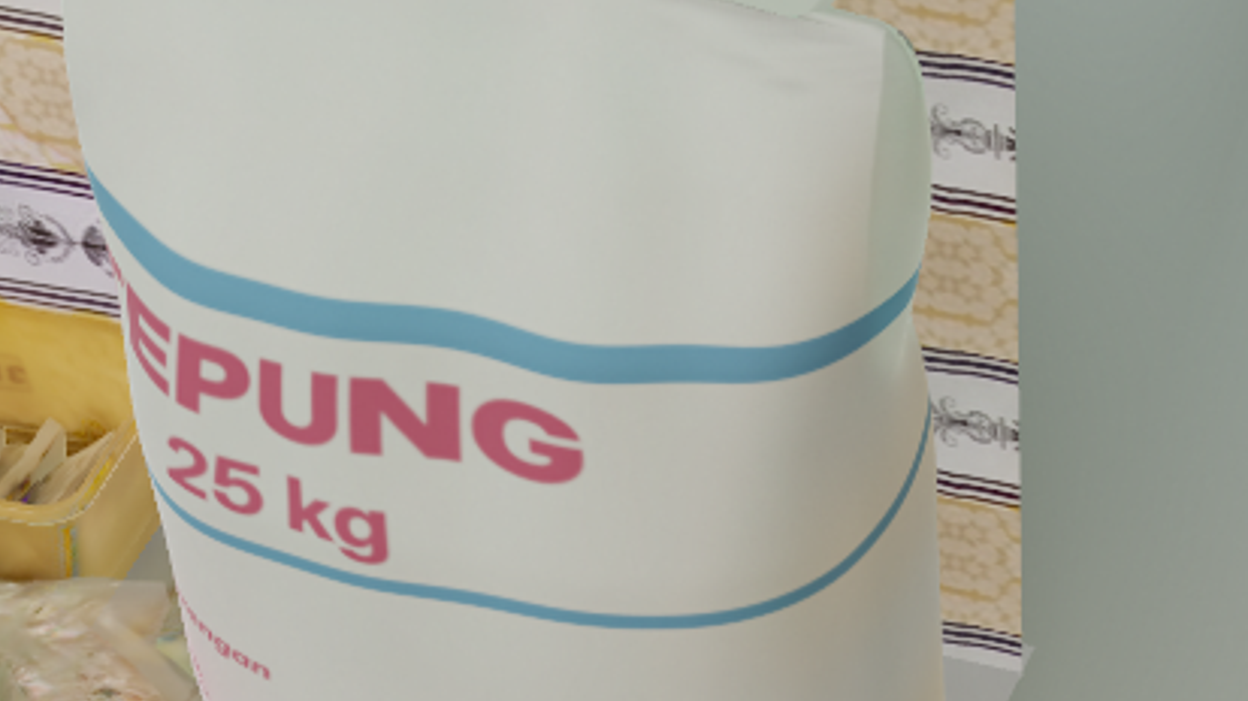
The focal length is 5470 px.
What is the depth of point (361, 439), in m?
2.387
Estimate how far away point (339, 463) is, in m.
2.396
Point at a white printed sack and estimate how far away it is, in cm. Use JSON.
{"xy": [509, 626], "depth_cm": 241.3}
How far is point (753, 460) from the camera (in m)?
2.343
